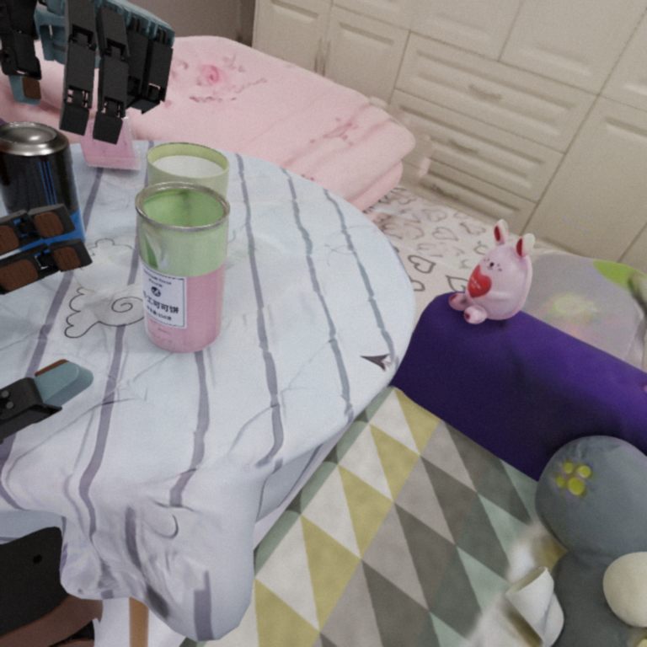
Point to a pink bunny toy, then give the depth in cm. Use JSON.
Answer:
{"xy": [493, 282], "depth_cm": 74.5}

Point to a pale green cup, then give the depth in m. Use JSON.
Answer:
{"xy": [214, 182], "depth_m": 0.446}

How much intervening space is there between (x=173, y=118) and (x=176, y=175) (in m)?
0.906

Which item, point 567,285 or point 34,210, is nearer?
point 34,210

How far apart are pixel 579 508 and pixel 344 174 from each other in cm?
97.0

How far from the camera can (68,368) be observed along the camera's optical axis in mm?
259

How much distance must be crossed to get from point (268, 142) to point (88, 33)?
91.3cm

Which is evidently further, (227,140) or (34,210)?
(227,140)

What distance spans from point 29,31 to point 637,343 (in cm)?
131.7

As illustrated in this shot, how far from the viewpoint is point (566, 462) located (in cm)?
70.8

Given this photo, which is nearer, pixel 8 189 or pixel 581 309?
pixel 8 189

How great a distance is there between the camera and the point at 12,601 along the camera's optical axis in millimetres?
613

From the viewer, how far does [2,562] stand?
643 mm

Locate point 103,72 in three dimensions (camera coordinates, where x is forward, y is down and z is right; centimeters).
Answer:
(39.4, -21.9, -19.2)

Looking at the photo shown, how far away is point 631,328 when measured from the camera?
1.145 metres

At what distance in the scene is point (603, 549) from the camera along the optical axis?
0.642 meters

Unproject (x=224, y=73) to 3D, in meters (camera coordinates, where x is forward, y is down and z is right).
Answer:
(1.549, -0.857, -0.340)

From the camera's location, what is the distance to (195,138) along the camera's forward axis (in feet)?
3.803

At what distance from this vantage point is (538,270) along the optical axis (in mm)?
1333
